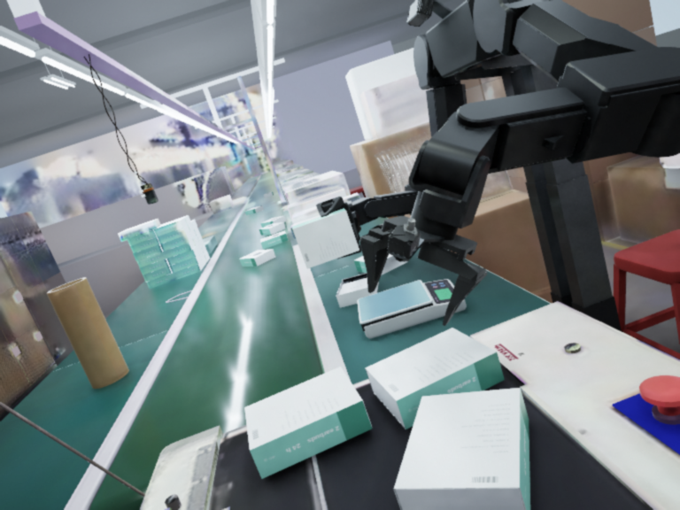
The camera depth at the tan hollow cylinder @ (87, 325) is 46.2 inches.
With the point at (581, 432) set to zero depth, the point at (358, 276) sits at 33.8 inches.
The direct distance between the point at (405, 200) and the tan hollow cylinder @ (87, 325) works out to 33.2 inches.
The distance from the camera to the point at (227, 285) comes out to 72.7 inches.
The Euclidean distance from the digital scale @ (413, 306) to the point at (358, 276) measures 14.1 inches.
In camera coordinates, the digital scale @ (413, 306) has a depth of 37.3 inches.
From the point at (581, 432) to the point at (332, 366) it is 20.8 inches.
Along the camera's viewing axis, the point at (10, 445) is 41.0 inches out.
